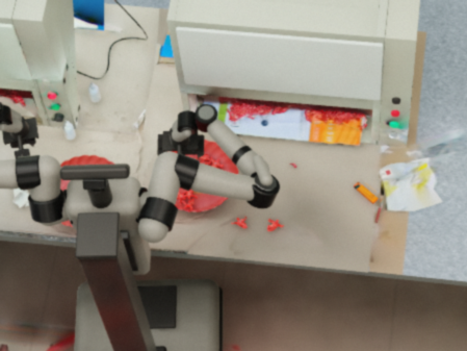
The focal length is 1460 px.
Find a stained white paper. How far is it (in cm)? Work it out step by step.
Pixel: (418, 195)
Opposite edges: (386, 194), (434, 179)
Apparent size = sqrt((434 - 386)^2 + (194 - 179)^2) = 50 px
Actual size: about 15.5 cm
Depth = focal length * actual size / apparent size = 1460 * 15.5 / 50 = 452.6 cm
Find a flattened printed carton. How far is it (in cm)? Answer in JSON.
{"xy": [294, 127], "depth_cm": 448.2}
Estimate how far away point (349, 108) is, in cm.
446.3
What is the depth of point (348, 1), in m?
3.979
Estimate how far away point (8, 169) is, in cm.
382.5
